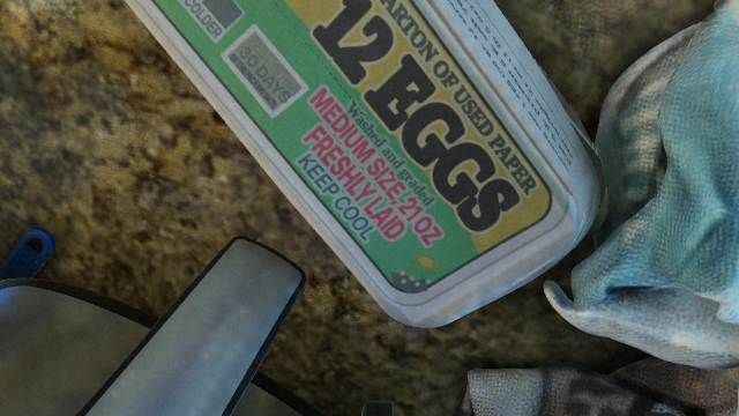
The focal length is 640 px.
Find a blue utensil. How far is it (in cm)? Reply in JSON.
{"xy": [34, 260], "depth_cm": 34.2}
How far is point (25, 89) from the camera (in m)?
0.311
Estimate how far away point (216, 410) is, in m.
0.188
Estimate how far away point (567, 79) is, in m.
0.265
